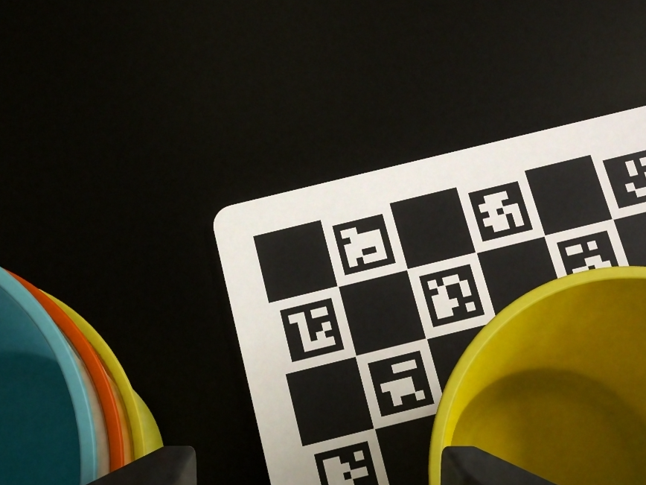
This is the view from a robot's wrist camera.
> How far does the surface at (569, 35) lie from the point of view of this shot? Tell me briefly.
Maybe 278 mm.
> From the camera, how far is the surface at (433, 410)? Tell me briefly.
Depth: 245 mm.
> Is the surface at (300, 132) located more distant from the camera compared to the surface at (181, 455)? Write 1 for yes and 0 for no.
1
